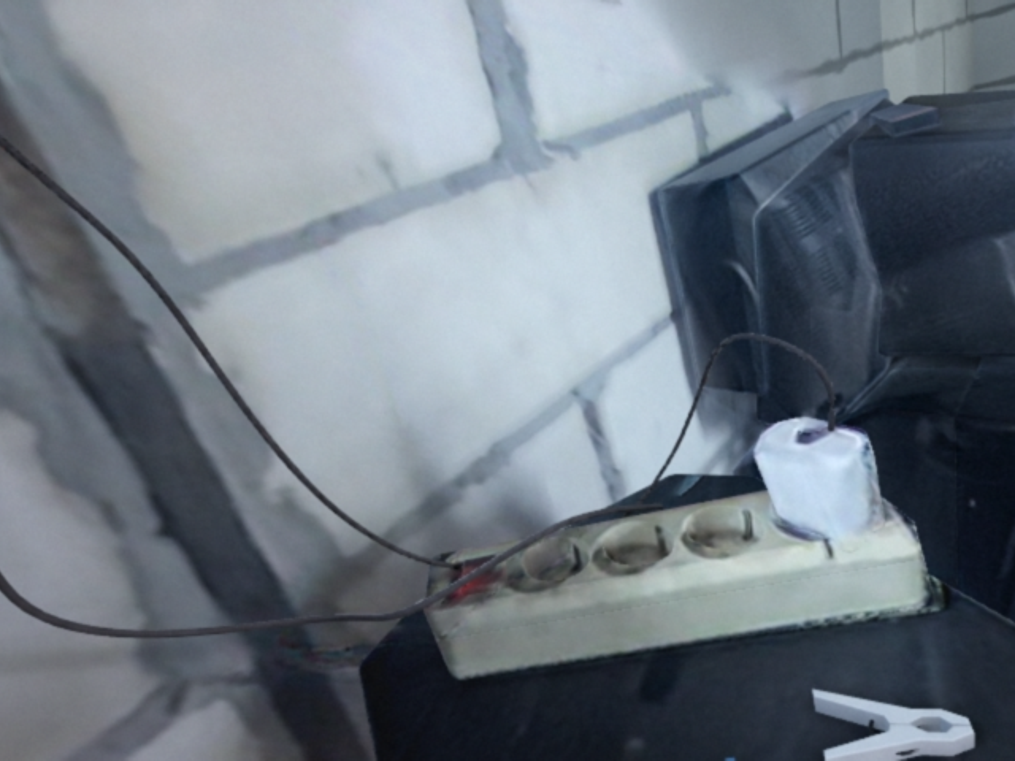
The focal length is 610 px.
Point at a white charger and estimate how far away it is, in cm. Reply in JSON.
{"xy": [828, 466], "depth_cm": 25.9}
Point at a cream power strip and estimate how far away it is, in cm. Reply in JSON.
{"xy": [501, 611], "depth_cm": 29.7}
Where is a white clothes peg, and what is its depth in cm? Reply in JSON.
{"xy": [925, 726], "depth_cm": 23.1}
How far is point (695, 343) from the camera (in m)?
0.758
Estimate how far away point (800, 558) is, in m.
0.271
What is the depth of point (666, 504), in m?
0.407
